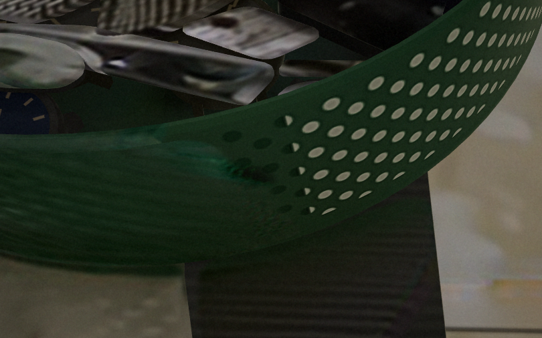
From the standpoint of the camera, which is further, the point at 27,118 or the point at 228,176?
the point at 27,118

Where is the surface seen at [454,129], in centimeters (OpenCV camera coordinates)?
(4.4, -0.9, 16.8)

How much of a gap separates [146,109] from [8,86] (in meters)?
0.033

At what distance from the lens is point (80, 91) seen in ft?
0.615

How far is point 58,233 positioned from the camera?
150 millimetres

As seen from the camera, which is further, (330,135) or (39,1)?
(39,1)

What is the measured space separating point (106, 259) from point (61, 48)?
0.053m

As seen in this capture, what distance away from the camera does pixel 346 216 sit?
0.547 ft

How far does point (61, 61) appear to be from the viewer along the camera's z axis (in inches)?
6.77

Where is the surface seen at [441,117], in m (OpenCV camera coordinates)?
(0.038, -0.012, 0.157)

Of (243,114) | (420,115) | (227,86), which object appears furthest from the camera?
(227,86)

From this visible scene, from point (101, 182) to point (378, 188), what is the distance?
66mm

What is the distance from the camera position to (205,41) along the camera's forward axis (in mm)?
181

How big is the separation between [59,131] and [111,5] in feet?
0.120

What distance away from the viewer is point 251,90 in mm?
169

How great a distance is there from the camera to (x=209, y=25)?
0.594ft

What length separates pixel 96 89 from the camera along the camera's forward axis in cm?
18.8
